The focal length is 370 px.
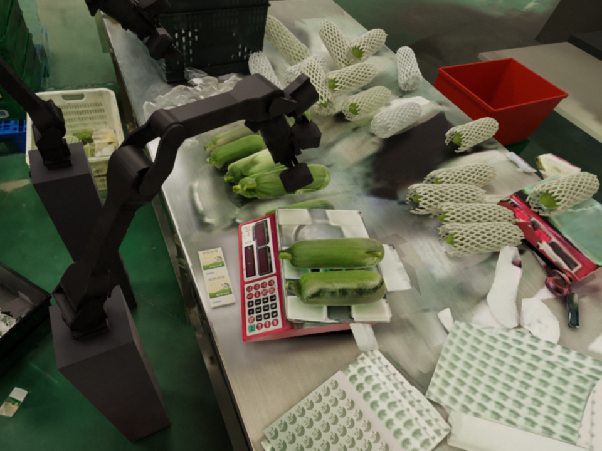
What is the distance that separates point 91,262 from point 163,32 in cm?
53.9

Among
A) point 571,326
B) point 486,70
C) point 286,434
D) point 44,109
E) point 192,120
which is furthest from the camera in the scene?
point 486,70

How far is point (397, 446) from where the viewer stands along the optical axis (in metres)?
0.681

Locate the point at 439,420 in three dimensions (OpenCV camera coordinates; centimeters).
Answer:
(26.4, 37.4, 72.2)

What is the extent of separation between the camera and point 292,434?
0.666 m

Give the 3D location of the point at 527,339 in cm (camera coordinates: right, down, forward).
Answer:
(48.6, 24.7, 82.3)

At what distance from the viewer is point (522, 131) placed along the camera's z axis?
201.8cm

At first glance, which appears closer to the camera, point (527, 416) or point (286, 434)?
point (286, 434)

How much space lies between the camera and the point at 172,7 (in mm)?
1122

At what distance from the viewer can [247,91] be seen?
607 mm

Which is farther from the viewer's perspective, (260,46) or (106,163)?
(106,163)

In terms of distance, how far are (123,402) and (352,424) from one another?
63.5 centimetres

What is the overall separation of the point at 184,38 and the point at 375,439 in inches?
49.91

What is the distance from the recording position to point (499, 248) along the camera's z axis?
3.403ft

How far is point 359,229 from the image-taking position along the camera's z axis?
34.80 inches

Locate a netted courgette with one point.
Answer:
(495, 234)

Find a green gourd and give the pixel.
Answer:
(369,290)

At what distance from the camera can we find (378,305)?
76.8cm

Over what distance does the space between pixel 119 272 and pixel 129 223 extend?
89.4cm
